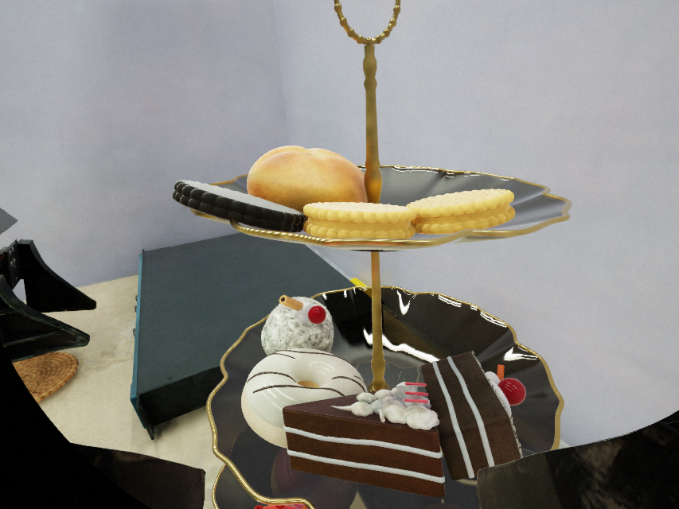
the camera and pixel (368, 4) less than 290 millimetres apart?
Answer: no
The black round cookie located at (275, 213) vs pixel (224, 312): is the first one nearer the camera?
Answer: yes
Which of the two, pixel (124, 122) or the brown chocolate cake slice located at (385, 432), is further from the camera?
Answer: pixel (124, 122)
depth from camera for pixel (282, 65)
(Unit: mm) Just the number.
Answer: 760
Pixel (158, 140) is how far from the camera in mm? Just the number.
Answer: 716
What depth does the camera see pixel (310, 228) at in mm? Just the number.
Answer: 139
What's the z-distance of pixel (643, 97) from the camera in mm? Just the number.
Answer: 216
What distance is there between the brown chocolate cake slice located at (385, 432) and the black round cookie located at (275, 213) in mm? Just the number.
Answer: 105
